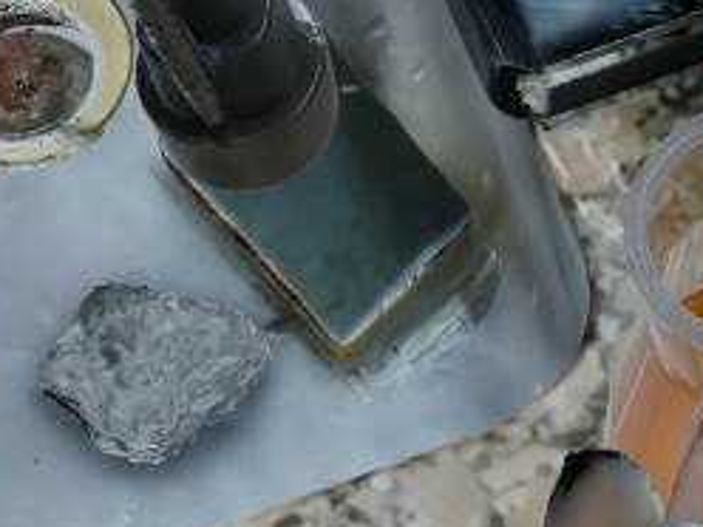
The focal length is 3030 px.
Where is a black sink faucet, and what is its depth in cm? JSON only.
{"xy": [219, 106], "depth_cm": 75.5}
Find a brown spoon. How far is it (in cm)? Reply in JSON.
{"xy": [585, 500], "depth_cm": 75.9}
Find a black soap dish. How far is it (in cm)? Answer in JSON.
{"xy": [522, 60], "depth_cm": 103.9}
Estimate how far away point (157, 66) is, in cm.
75.3
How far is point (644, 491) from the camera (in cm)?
77.3
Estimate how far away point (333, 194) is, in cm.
114.3
